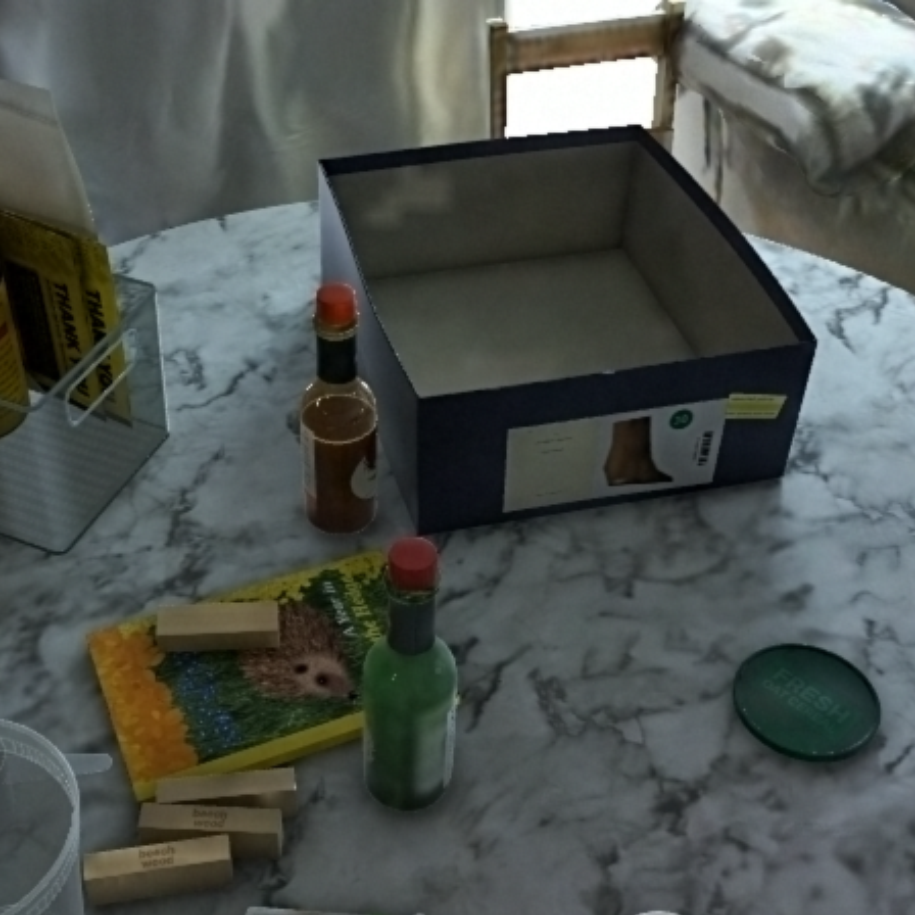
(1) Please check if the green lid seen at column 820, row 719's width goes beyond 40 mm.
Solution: yes
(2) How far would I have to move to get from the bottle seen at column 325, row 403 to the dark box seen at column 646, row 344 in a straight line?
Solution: 338 mm
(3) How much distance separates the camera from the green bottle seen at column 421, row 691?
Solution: 677 mm
